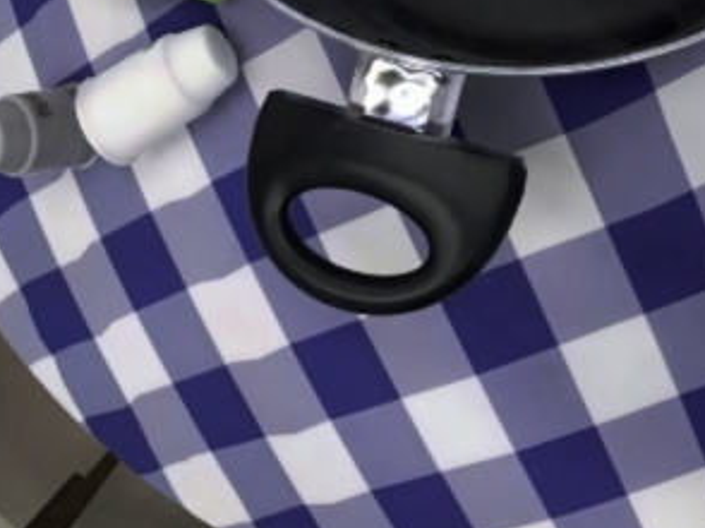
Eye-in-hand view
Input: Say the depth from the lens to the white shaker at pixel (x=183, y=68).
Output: 0.285 meters
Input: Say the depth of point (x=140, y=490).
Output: 1.471 meters
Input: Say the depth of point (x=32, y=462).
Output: 1.589 meters
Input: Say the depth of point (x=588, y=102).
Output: 0.267 meters
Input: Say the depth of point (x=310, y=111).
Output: 0.197 meters
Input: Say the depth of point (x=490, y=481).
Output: 0.329 meters
